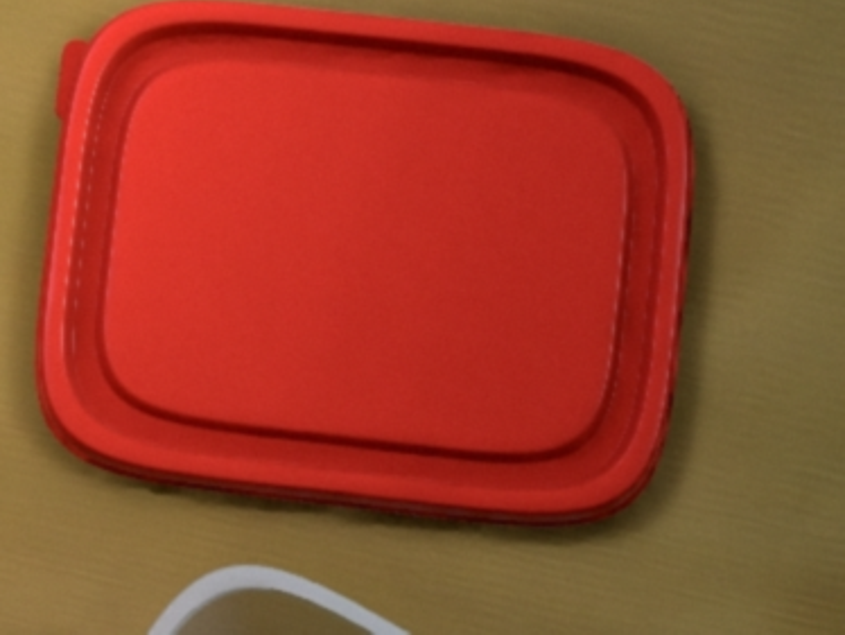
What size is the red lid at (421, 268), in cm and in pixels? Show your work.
Real size: about 15.3 cm
Edges: (47, 229), (684, 296)
Size in the image = sqrt((684 - 47)^2 + (296 - 229)^2) = 641 px
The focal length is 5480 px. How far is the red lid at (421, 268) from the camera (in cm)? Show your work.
Depth = focal length * real size / size in the image = 5480 * 15.3 / 641 = 130.8 cm
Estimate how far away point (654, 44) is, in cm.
133.0
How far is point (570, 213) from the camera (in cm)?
131.3
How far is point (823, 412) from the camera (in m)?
1.306
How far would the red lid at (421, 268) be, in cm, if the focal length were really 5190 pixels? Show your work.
Depth = focal length * real size / size in the image = 5190 * 15.3 / 641 = 123.9 cm
